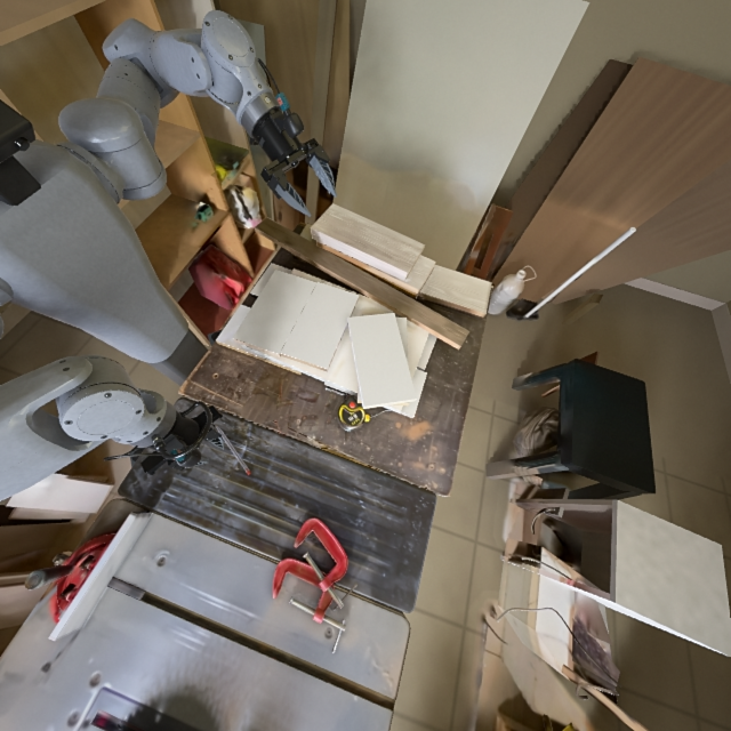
foreground pick, the surface at (235, 592) vs the wooden board at (353, 227): surface at (235, 592)
the long wooden strip at (275, 232) vs the surface at (209, 588) nearer: surface at (209, 588)
estimated depth of the brown edged white panel at (332, 308) (centimetres): 76.8
